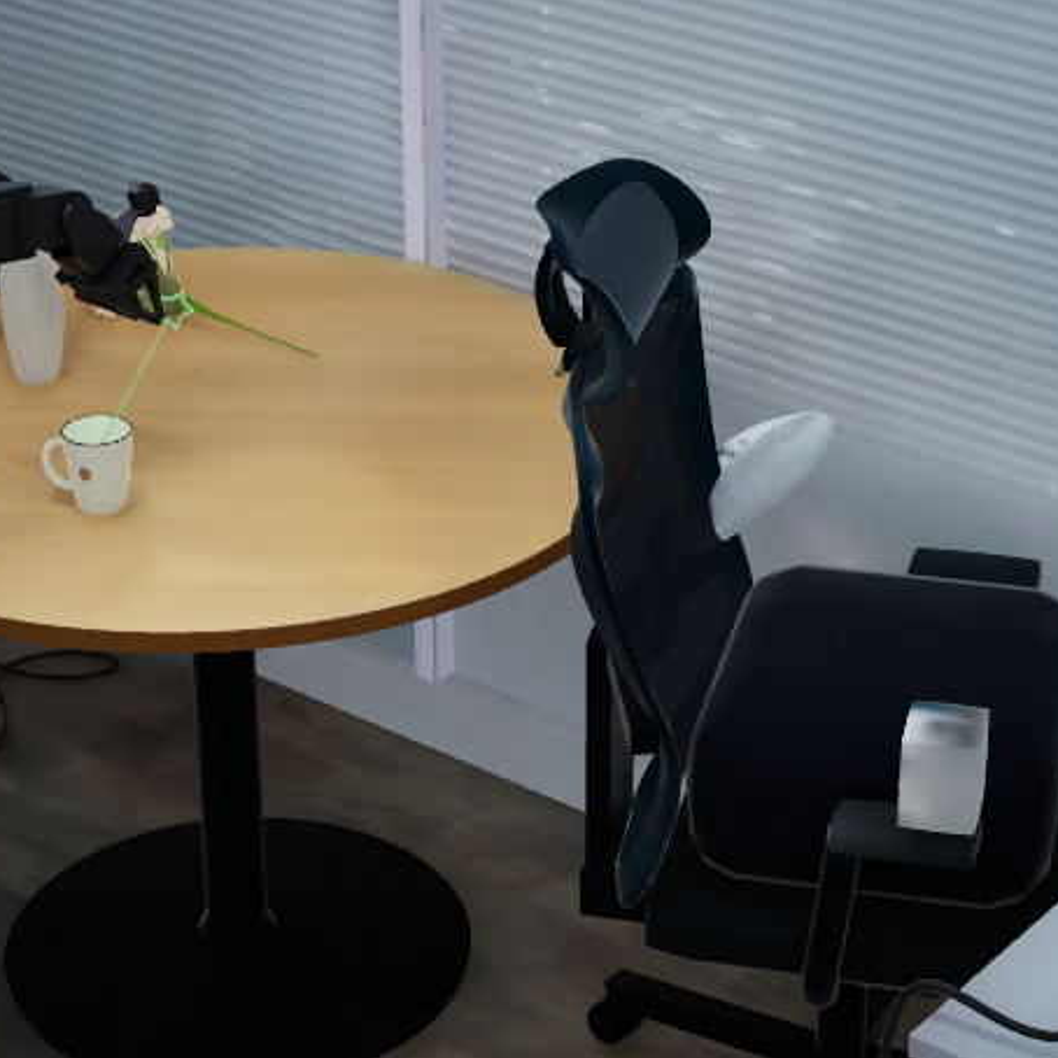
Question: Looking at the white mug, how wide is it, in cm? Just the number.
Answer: 10

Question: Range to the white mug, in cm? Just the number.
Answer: 382

